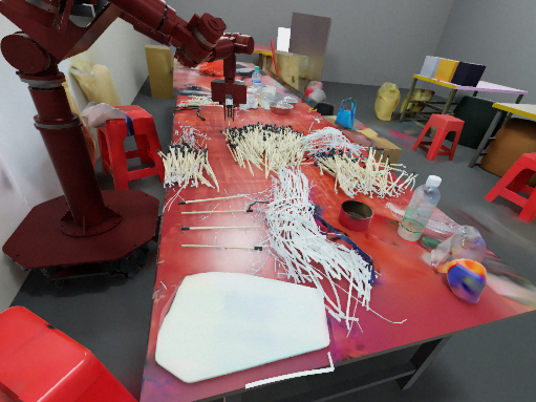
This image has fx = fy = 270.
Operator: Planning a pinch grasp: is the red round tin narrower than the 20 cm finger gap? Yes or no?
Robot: Yes.
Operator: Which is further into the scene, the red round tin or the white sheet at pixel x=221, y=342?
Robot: red round tin
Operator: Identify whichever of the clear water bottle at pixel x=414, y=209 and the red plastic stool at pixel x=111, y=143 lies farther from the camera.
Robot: red plastic stool
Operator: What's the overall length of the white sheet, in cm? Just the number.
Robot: 31.9
